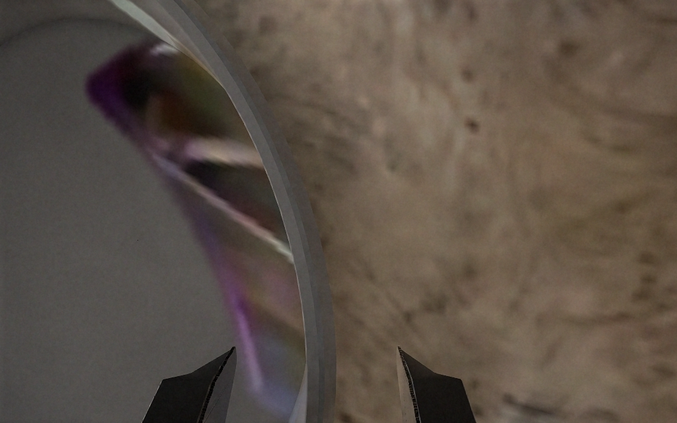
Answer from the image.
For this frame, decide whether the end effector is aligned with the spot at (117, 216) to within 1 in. No.
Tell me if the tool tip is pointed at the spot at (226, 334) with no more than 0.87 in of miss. No.
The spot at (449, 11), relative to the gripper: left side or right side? Right.
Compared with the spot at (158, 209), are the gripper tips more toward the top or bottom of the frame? Bottom.
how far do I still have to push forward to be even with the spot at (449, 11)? Approx. 1.1 in.
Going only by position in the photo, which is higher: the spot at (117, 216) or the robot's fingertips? The spot at (117, 216).
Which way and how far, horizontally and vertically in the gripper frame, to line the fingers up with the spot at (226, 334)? Left 1.2 in; down 0.5 in.
